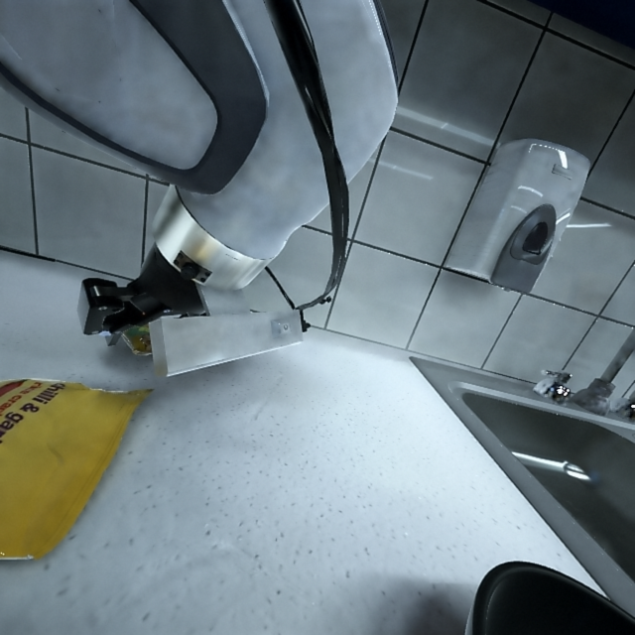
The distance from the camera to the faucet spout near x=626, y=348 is forty-nine centimetres.
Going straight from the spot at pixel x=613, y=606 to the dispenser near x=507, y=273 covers forty centimetres.
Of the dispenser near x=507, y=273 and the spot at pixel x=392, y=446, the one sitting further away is the dispenser near x=507, y=273.
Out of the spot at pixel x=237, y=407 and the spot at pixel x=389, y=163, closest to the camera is the spot at pixel x=237, y=407.
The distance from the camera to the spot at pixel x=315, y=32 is nine centimetres.
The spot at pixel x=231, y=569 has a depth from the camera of thirteen centimetres.
